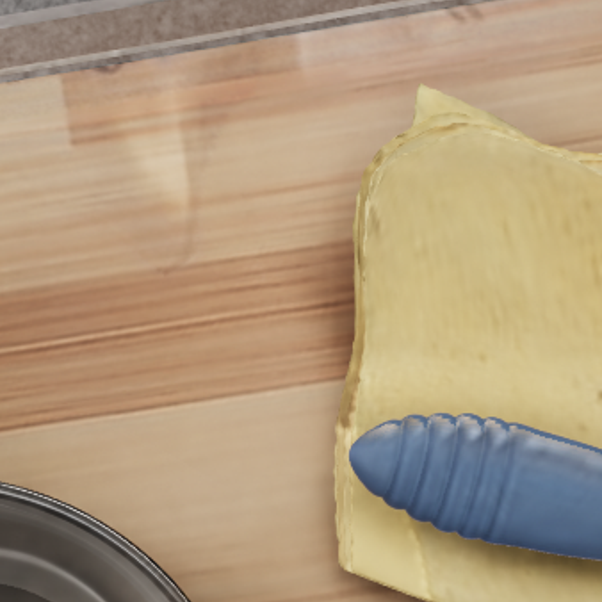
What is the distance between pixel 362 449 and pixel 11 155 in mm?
104

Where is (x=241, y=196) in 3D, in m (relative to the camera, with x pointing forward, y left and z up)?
(0.278, 0.014, 0.023)

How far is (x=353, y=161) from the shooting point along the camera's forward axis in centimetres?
28.2

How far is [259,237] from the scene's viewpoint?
0.910 feet

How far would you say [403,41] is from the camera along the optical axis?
28.7cm

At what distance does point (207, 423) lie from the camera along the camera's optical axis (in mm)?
270

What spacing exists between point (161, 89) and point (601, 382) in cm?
11.7

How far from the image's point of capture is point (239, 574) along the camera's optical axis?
0.266m

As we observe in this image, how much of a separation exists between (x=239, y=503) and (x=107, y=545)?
53 mm

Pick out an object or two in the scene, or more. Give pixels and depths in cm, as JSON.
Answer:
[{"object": "fork", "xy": [515, 469], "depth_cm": 24.8}]

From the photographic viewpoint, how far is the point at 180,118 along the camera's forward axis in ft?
0.917

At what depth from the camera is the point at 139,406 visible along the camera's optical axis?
0.884ft

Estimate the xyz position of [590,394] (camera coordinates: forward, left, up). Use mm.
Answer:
(270, -62, -21)

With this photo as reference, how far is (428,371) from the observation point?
267mm
